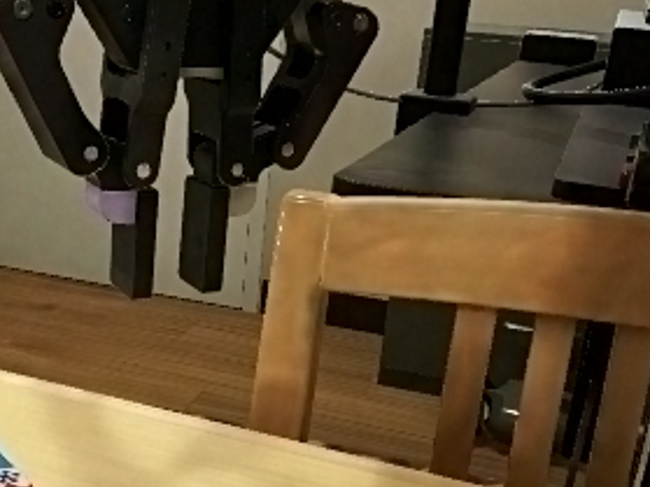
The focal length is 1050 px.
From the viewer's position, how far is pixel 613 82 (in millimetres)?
1163

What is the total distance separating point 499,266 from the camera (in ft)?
2.079

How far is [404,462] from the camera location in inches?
86.48

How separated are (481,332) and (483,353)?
13 millimetres

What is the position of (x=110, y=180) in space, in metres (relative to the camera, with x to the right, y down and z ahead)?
(-0.068, -0.020, 0.327)

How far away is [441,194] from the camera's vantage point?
0.714 metres

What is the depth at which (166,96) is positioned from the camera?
320mm

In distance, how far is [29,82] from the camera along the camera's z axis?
0.299 metres

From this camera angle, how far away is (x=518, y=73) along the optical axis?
1518 mm

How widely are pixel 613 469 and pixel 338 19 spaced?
39.1cm

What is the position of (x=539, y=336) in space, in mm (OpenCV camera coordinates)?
(125, 56, 640)

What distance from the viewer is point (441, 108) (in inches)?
42.38
